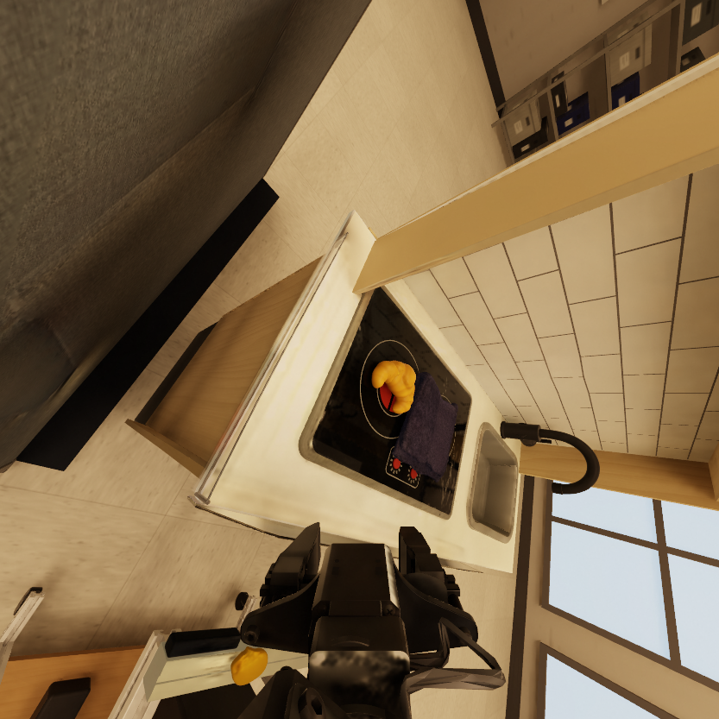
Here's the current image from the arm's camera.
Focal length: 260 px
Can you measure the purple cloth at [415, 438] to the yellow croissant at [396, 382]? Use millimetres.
68 mm
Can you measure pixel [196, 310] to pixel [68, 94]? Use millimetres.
731 mm
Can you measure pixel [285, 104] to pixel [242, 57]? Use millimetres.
338 mm
